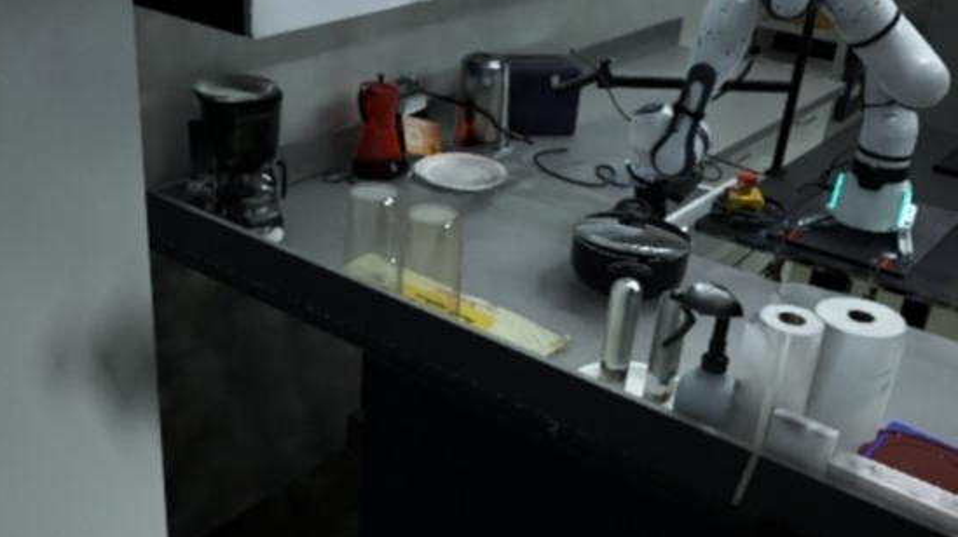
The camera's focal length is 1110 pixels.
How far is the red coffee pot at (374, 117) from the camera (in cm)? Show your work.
Physical size ≈ 19.9 cm
Opposite edges: (376, 80), (376, 163)
Apparent size = 163 - 80 = 83 px
Depth = focal length · physical size / apparent size = 1110 · 19.9 / 83 = 266.1 cm
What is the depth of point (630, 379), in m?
1.98
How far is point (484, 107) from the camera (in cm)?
284.8
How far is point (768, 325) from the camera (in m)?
1.60
